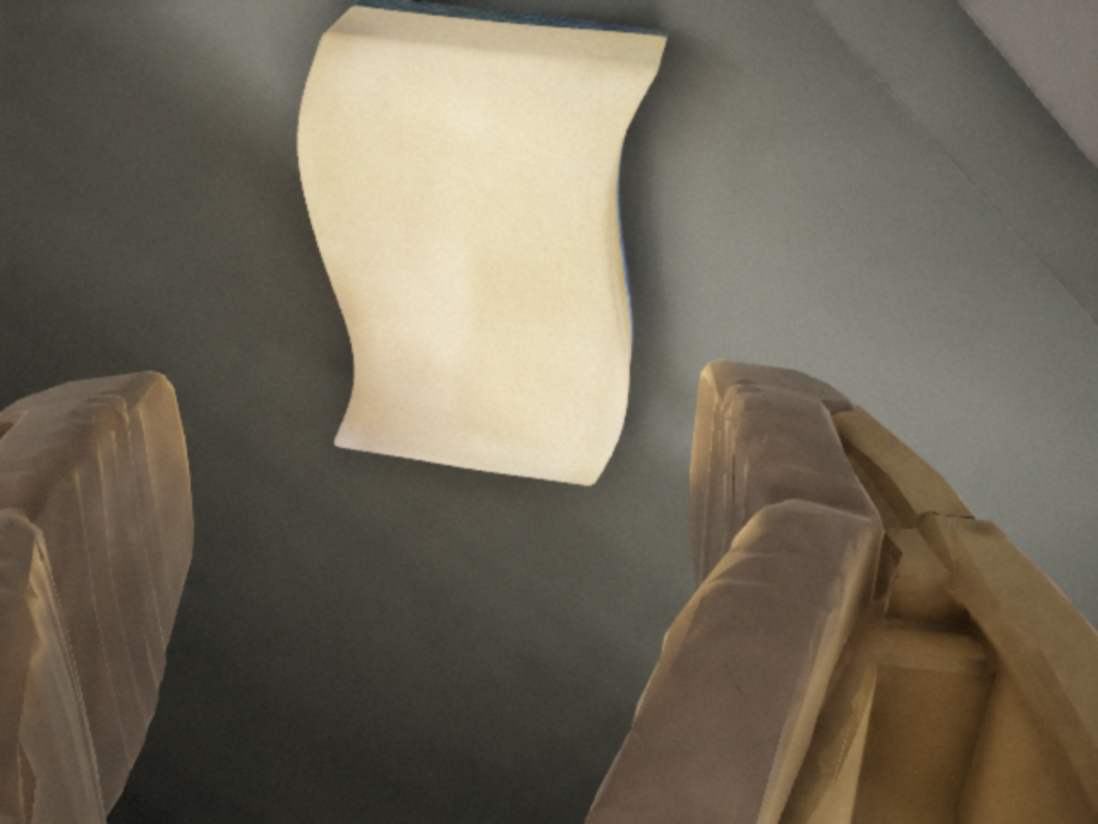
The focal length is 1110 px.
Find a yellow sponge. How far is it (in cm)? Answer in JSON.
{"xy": [510, 229], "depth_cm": 24.6}
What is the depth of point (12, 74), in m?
0.274
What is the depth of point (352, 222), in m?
0.250
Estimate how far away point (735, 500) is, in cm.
10.0
